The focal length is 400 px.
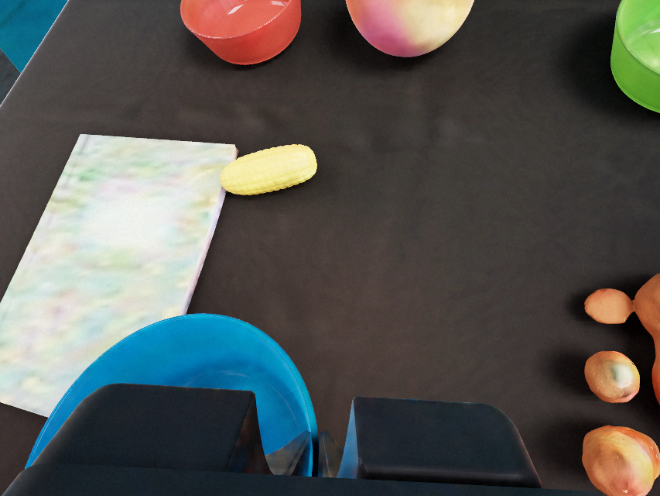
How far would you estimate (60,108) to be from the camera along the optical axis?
44.6 cm

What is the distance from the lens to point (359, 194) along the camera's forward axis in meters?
0.323

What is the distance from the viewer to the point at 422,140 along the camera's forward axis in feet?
1.074

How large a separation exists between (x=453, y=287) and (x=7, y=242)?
0.405m

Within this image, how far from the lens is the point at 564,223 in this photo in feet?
0.905

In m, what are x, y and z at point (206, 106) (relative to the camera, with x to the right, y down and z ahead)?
(-0.120, -0.138, 0.398)

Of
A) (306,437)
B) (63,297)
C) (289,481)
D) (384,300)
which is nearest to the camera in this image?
(289,481)

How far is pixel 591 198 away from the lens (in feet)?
0.911

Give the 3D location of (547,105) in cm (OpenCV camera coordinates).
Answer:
(17.5, -11.4, 31.3)

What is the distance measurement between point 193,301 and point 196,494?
0.989 ft

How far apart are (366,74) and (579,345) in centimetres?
28.1

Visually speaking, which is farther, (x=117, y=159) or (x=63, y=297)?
(x=117, y=159)

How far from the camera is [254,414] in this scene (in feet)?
0.166

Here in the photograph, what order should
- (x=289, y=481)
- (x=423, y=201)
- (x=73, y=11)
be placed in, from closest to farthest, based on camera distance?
(x=289, y=481) → (x=423, y=201) → (x=73, y=11)

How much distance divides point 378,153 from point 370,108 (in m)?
0.049

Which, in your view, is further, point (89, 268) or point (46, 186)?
point (46, 186)

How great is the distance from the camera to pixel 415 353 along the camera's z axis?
0.268 m

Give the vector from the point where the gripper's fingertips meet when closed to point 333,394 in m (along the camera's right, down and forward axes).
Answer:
(0.008, 0.026, 0.119)

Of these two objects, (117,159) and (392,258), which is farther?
(117,159)

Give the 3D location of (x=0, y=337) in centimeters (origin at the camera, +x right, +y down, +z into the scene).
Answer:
(-26.7, 7.3, 34.1)

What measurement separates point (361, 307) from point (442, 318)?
0.057m

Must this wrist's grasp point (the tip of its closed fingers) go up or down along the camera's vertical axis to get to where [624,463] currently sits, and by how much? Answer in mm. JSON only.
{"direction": "down", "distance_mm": 29}

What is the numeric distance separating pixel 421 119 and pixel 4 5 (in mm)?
915

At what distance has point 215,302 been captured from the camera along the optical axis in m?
0.317

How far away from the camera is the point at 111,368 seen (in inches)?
7.16

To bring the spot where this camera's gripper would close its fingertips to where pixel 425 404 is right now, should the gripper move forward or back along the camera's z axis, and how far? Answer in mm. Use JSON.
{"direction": "back", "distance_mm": 103}

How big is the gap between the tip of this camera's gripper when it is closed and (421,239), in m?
0.181
